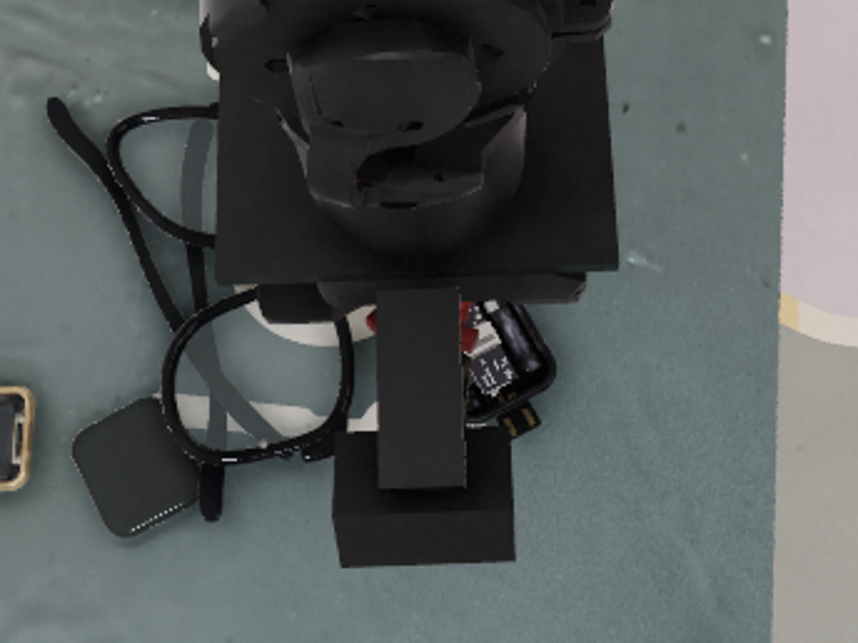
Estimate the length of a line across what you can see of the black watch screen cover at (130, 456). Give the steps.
Real size ≈ 4.2 cm
Opposite edges: (108, 414), (165, 520)
Apparent size = √((165 - 108)² + (520 - 414)²) = 120 px
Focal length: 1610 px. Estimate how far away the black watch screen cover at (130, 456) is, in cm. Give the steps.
Distance from the camera = focal length · real size / apparent size = 1610 · 4.2 / 120 = 56.4 cm
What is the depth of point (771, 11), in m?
0.61
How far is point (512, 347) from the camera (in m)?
0.55
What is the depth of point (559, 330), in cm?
56.1
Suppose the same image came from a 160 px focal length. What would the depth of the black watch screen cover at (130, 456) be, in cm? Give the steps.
Distance from the camera = focal length · real size / apparent size = 160 · 4.2 / 120 = 5.6 cm
